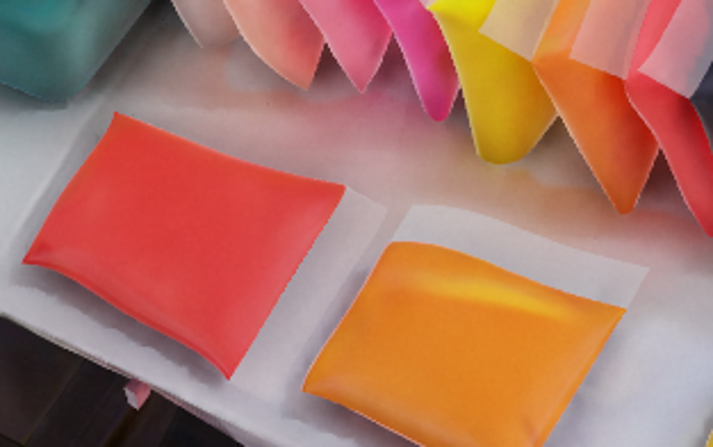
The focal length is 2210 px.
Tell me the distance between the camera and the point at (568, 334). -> Close to 20.2 in.
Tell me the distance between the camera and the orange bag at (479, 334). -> Close to 20.1 in.
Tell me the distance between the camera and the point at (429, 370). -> Close to 19.9 in.
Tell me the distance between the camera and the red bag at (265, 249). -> Close to 20.9 in.
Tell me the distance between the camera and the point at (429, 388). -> Close to 19.9 in.
